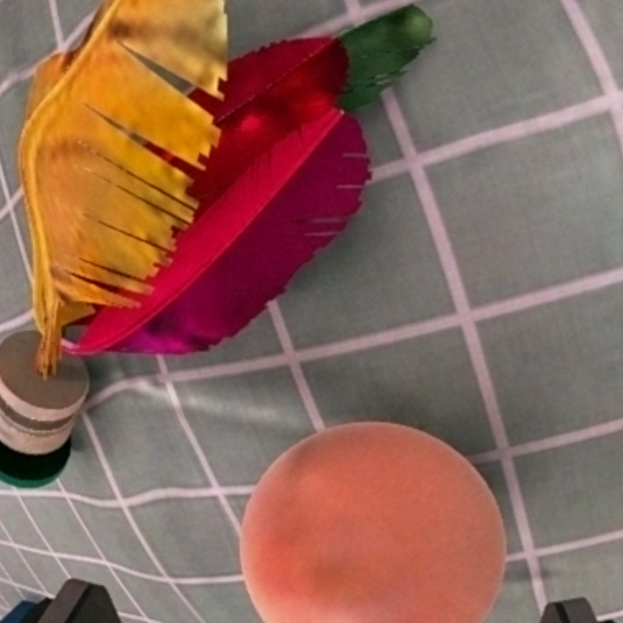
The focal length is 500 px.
**Question:** Which side of the fingers is pixel (452, 145) on, and how far over? (Unit: centimeters) Roughly is fine.
**Answer:** right: 3 centimeters

**Question:** How far is pixel (387, 73) from the fingertips, broken down into sideways, up-down and forward-back? (Unit: centimeters) Roughly is fine.
**Answer:** right: 1 centimeter, up: 11 centimeters, forward: 5 centimeters

**Question:** how far do the fingers have to go forward to get to pixel (452, 145)
(Unit: centimeters) Roughly is fine.
**Answer:** about 5 centimeters

